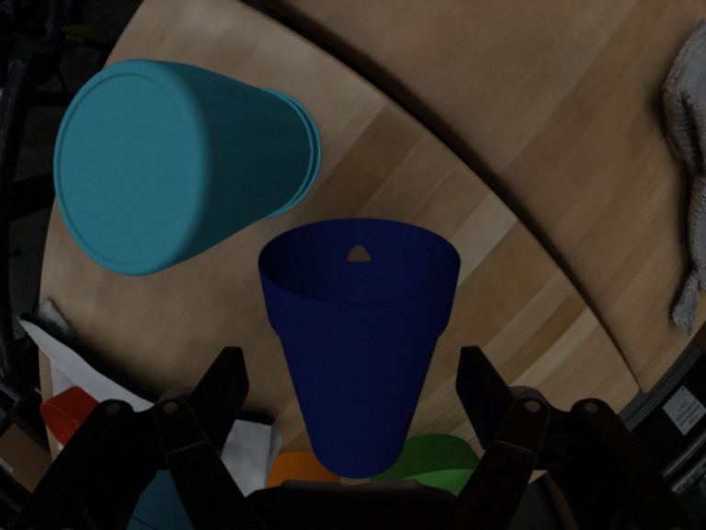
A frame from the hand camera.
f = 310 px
As the crow flies, point <52, 135> to the white cloth seen at <105, 384> is 180.8 centimeters.
Seen from the camera, the white cloth seen at <105, 384> lies at a depth of 21.1 centimeters.
Point <325, 139> and the dark blue cup seen at <388, 332> are 11.1 centimeters apart.
When the dark blue cup seen at <388, 332> and point <224, 18> are compared by distance to the camera, the closer is the dark blue cup seen at <388, 332>.
Point <347, 63> has a depth from the camera of 21.9 centimeters.
